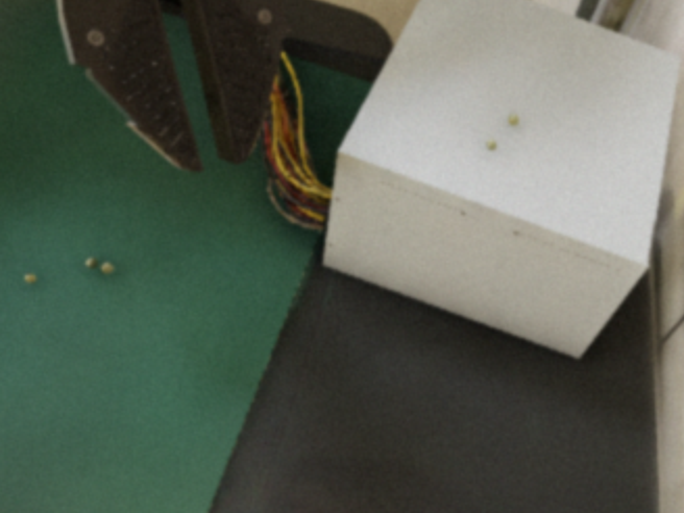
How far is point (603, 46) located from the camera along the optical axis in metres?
0.372

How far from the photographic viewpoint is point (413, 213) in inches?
12.55

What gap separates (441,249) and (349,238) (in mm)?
44

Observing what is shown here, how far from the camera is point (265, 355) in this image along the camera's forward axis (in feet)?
1.102

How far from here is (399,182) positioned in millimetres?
308

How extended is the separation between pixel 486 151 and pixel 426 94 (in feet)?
0.129

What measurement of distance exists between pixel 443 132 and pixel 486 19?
3.41 inches

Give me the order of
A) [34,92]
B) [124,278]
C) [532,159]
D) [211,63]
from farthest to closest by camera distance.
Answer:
[34,92], [124,278], [532,159], [211,63]

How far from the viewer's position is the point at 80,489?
0.967 feet

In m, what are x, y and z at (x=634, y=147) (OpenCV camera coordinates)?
(0.135, -0.051, 0.331)

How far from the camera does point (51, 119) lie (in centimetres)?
40.4

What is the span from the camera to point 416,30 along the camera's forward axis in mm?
360

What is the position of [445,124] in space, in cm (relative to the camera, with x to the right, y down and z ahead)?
(4.5, -5.7, 32.5)

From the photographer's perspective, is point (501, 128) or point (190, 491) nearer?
point (190, 491)

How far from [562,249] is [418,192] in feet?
0.210

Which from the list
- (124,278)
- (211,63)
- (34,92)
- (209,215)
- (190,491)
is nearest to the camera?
(211,63)

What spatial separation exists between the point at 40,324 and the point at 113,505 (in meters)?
0.088

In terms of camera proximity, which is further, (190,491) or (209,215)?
(209,215)

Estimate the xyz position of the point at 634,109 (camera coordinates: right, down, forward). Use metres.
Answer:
(0.140, -0.071, 0.347)

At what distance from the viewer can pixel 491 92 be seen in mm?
340

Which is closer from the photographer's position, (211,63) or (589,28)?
(211,63)

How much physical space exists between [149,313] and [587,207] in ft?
0.643

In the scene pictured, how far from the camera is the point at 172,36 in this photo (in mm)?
452
